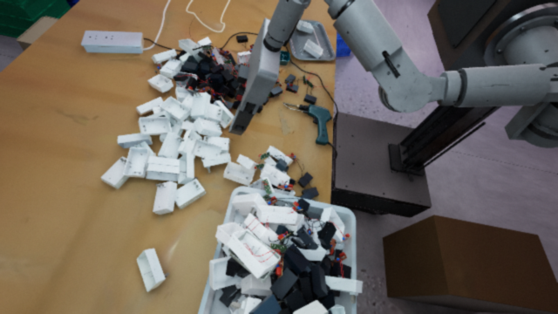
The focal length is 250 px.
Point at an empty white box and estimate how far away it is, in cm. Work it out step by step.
Position in the image: (207, 149)
Edges: (192, 145), (219, 154)
Span in pixels = sqrt((219 - 192)^2 + (154 - 145)^2) = 28 px
Actual span: about 8.9 cm
Distance = focal length * actual span / span in pixels = 250 * 8.9 / 28 = 79.5 cm
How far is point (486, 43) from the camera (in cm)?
60.9
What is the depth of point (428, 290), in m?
1.11
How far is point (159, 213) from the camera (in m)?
0.69
